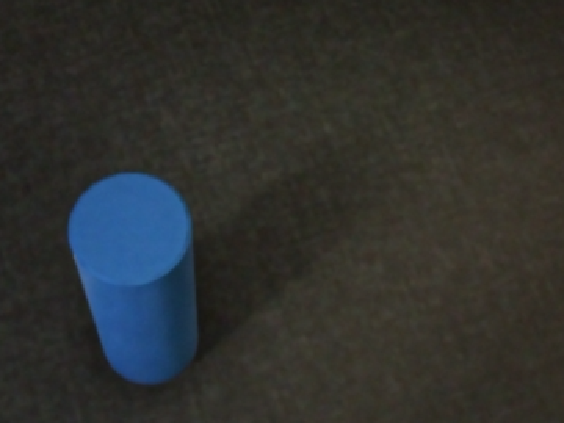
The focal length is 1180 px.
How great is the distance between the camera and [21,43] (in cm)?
21.9

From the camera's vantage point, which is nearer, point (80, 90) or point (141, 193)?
point (141, 193)

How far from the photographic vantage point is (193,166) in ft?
0.690

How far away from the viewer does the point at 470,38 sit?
22.4 cm

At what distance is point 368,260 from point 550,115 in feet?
0.147

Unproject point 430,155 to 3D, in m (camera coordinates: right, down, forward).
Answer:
(0.027, -0.010, 0.213)

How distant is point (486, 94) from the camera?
219 millimetres

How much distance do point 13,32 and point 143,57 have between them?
2.5 centimetres

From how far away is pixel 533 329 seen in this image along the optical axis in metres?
0.201

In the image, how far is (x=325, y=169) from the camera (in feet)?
0.693

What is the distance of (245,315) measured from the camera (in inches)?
7.86

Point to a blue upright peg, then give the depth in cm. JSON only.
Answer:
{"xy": [144, 289], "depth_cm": 15.1}

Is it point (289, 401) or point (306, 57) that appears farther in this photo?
point (306, 57)

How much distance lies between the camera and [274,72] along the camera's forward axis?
219 mm

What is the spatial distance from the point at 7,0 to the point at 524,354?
115 mm

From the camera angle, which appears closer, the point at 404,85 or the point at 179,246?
the point at 179,246

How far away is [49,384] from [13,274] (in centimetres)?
2.1

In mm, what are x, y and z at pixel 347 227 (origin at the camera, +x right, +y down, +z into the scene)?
(11, 3, 207)
